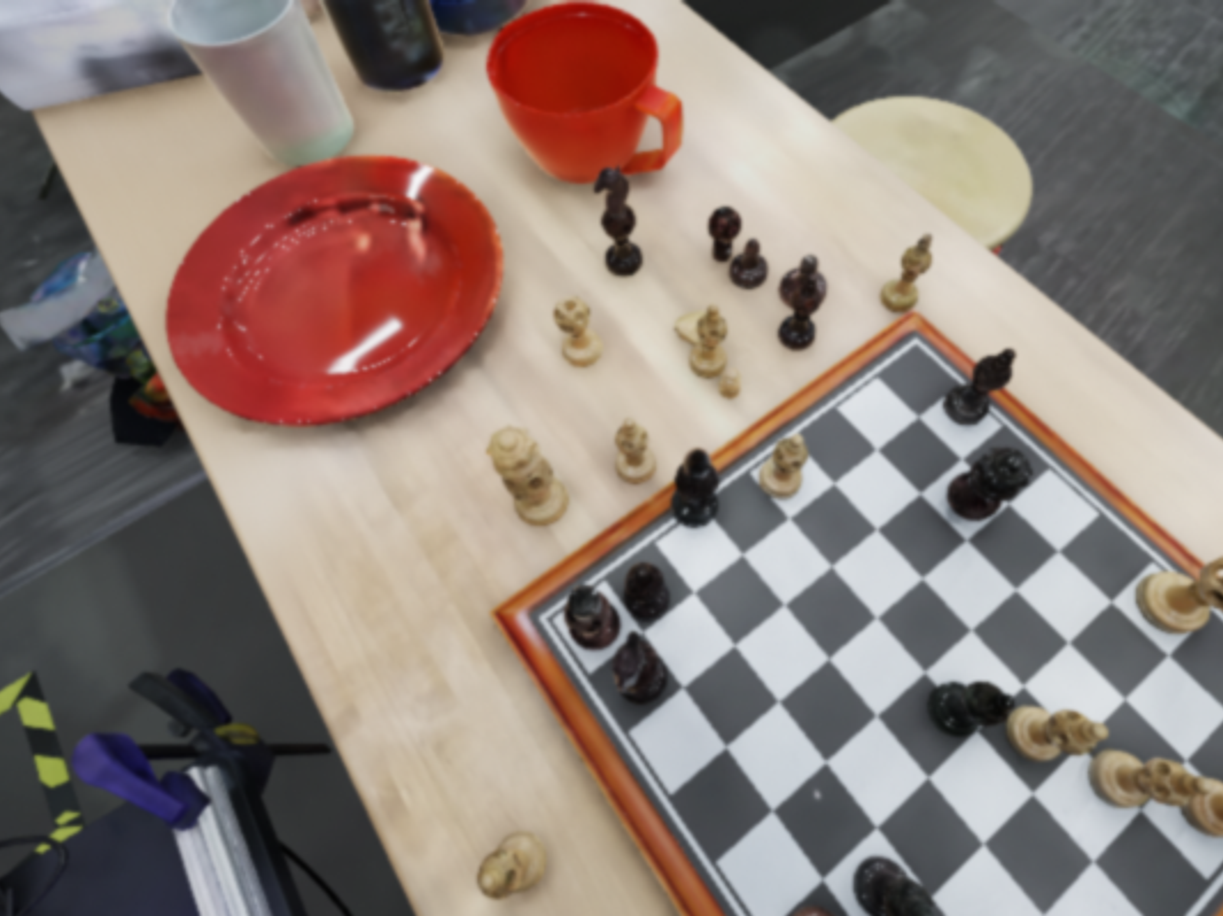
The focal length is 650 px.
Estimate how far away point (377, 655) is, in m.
0.408
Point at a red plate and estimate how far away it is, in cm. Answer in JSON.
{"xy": [372, 297], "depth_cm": 51.6}
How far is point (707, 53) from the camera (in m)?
0.632
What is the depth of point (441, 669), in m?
0.404
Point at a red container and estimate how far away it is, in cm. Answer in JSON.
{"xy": [588, 51], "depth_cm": 57.4}
